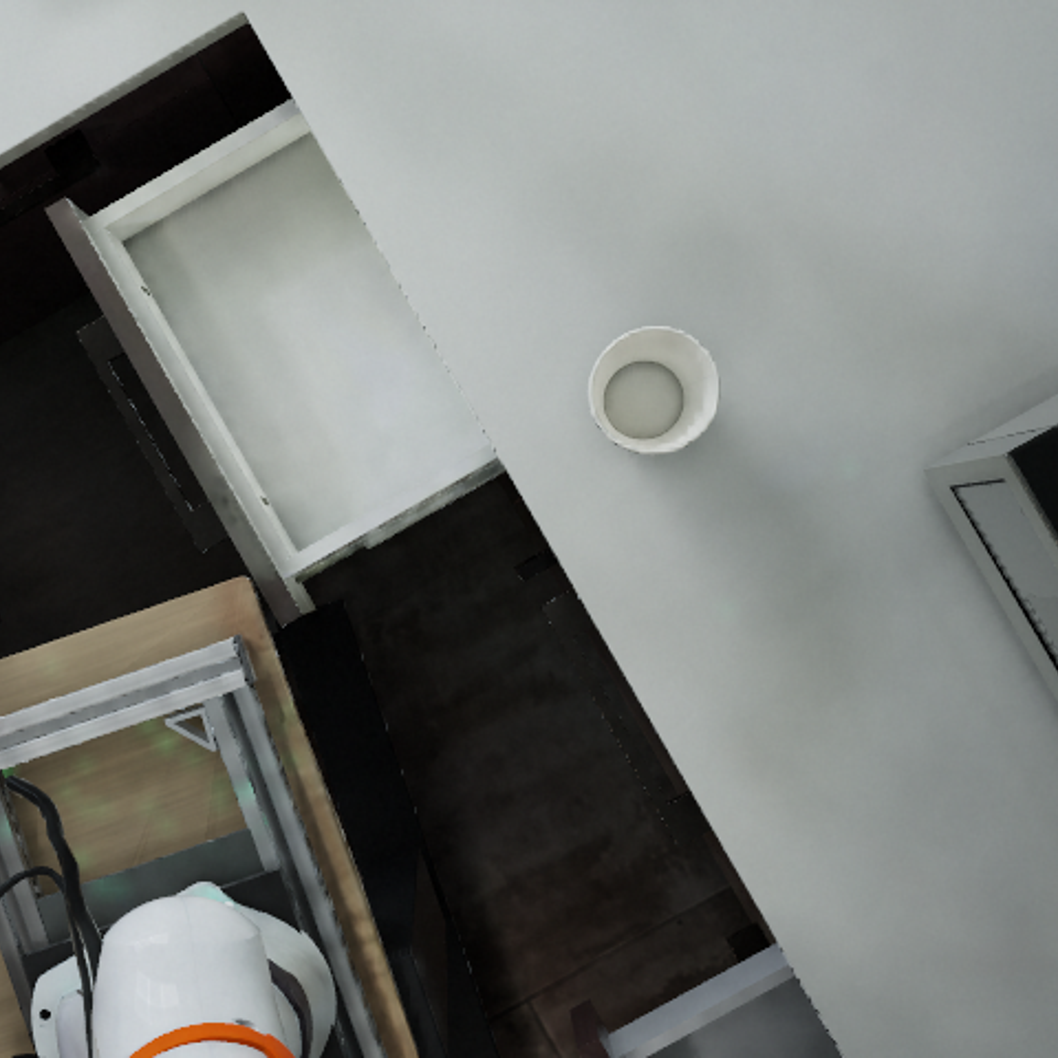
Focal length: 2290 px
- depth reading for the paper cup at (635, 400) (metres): 1.7
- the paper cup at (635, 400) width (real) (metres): 0.1
